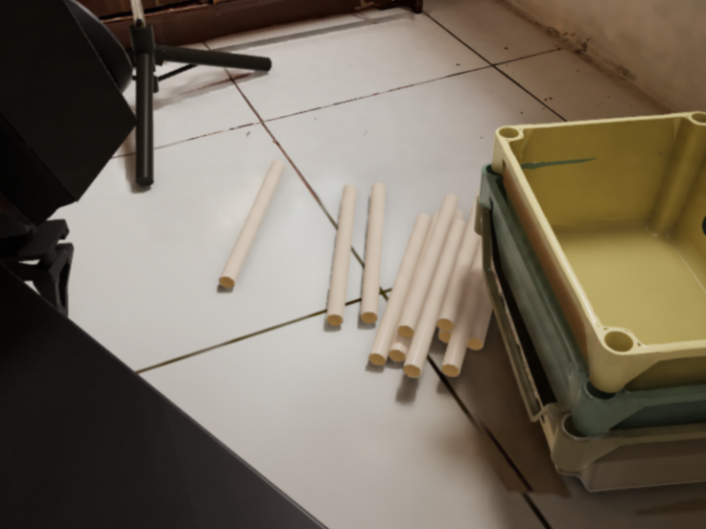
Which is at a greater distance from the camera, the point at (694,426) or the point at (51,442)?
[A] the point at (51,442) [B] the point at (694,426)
B
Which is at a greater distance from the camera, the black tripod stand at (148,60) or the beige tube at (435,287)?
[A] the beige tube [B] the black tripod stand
B
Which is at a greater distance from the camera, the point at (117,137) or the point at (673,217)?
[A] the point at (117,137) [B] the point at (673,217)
B
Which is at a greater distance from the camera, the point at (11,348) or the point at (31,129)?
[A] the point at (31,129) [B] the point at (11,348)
B
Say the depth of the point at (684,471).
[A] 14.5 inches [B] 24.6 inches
B
